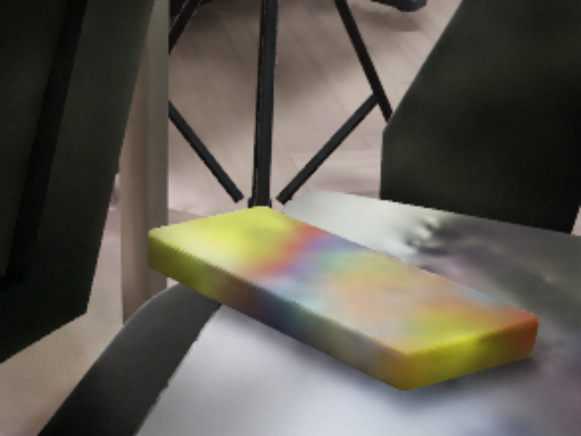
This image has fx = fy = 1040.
The image puts the point at (x=359, y=153) at a depth of 170 centimetres.
The real-world distance between the point at (x=24, y=431) and the point at (x=20, y=327) is approximately 70 centimetres.
The range from the camera to the point at (x=488, y=385) is 35 centimetres.
The point at (x=478, y=22) lies at roughly 43 centimetres from the camera.
The point at (x=437, y=339) sits 34 centimetres from the camera.
Relative to the camera, the point at (x=308, y=127) is deeper than the point at (x=24, y=431) by 69 centimetres.
